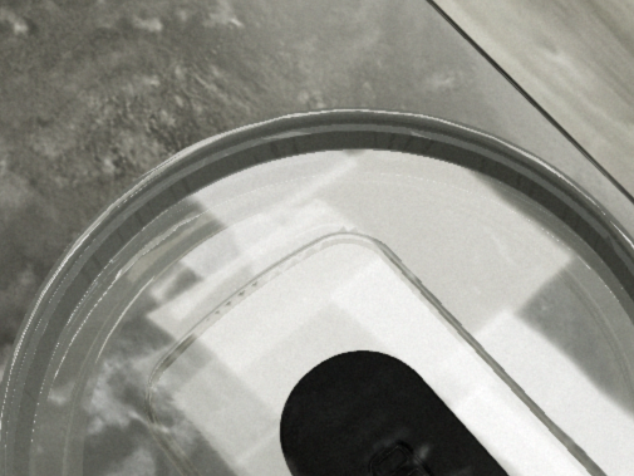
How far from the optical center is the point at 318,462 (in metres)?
0.117

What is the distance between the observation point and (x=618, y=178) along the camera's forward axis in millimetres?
1098

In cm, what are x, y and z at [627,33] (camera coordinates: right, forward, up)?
(33.4, 112.4, 22.1)

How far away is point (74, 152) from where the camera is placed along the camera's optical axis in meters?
0.225

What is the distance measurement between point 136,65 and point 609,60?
971mm

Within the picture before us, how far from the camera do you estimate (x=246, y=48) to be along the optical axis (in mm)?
227

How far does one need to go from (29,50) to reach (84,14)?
0.55 inches

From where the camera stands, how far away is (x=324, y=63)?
22.6 cm

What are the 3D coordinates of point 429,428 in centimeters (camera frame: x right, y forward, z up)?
(1.3, 11.8, -2.1)

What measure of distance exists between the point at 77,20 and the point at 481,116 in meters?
0.089

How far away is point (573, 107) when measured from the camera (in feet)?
3.652

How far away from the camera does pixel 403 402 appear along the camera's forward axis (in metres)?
0.120

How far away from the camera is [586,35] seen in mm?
1125

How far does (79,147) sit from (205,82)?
3.0cm

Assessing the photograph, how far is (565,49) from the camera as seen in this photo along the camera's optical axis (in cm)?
112.4

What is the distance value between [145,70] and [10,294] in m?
0.054

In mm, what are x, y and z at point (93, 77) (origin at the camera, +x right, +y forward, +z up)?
(-47, 228, 34)
